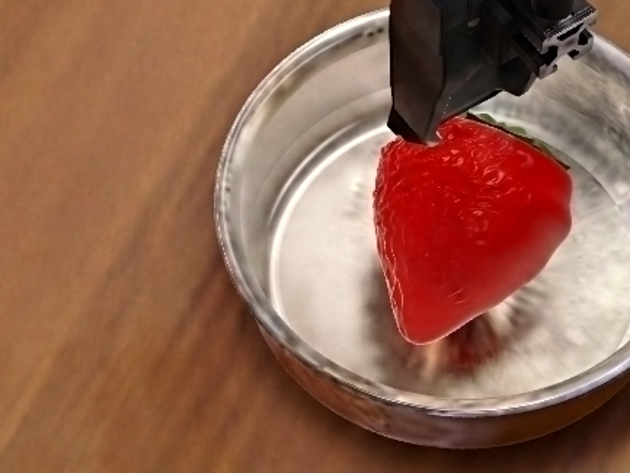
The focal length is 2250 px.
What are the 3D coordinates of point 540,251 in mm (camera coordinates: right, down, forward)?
(44, 3, 433)

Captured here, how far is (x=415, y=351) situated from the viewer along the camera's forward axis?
0.449 metres

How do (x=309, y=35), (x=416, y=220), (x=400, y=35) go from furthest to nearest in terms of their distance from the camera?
(x=309, y=35) > (x=416, y=220) > (x=400, y=35)

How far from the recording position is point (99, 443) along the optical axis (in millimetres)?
441

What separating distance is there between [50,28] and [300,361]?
0.118m

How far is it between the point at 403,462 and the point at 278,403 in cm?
2.8

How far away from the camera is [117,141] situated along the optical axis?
18.88 inches

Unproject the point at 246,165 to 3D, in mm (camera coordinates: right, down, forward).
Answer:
(-14, -14, 446)

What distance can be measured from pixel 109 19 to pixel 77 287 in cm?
6.9

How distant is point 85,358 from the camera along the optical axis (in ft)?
1.480

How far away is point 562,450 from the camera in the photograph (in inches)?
17.24

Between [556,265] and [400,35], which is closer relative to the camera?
[400,35]

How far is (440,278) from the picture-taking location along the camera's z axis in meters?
0.430

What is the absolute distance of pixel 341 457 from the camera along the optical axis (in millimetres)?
438

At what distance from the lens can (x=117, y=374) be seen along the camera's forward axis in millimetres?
449

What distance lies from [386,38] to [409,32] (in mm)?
112

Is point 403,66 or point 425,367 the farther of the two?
point 425,367

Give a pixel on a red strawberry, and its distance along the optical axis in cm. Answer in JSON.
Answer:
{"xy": [443, 259], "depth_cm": 42.9}
